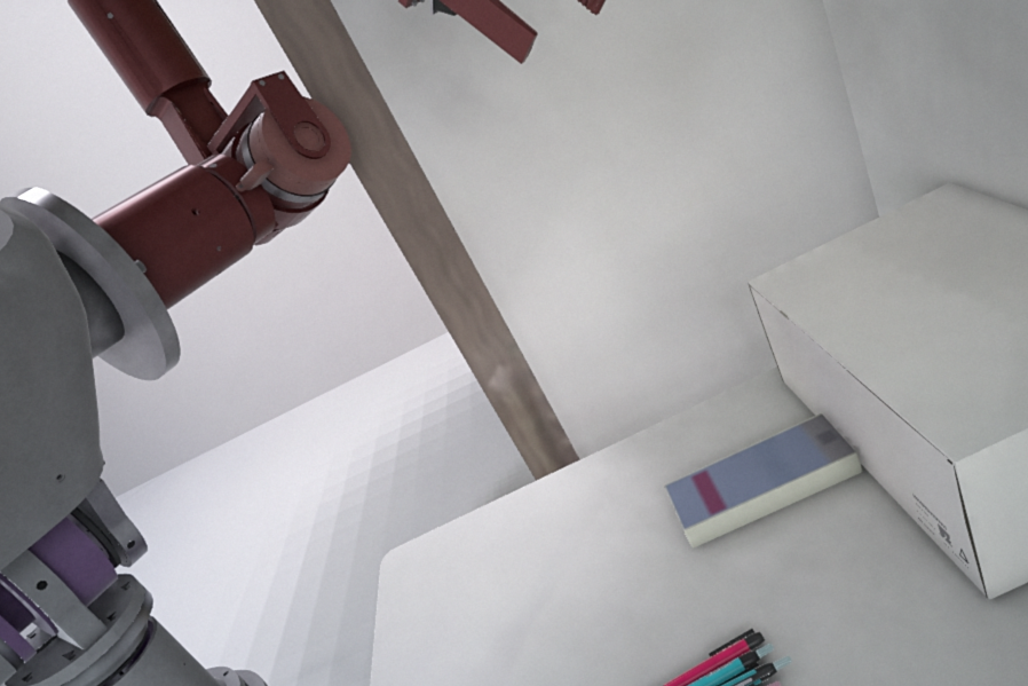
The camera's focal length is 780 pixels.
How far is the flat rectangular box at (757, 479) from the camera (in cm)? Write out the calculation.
Physical size ≈ 15.6 cm
Opposite edges: (677, 516), (845, 440)
Size in the image = √((845 − 677)² + (516 − 440)²) = 184 px
Depth = focal length × physical size ÷ size in the image = 780 × 15.6 ÷ 184 = 66.1 cm
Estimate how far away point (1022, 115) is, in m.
0.596
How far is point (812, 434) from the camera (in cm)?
68.5
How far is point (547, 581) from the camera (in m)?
0.709
